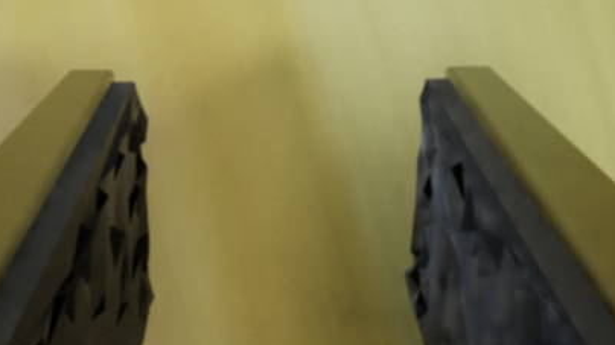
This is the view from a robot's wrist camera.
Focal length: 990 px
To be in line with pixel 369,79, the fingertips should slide 1.2 centimeters to the right.
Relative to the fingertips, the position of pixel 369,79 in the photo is higher.
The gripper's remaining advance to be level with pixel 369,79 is 3.7 centimeters.
